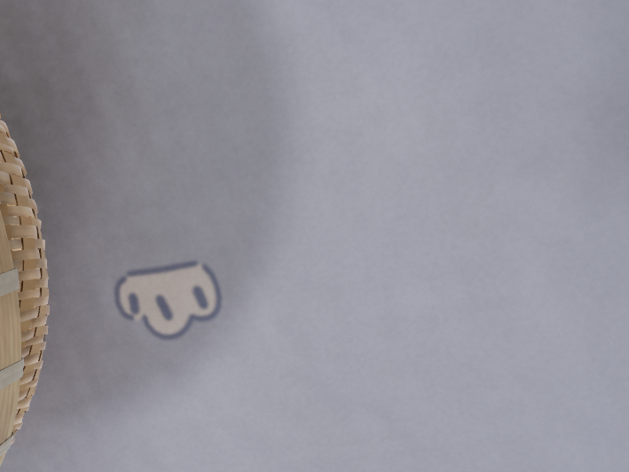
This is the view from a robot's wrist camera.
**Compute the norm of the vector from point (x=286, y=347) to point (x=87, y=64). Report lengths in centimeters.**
Roughly 15.0 cm.

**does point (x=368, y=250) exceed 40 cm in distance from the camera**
No.

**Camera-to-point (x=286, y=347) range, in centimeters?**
Roughly 24.9 cm.

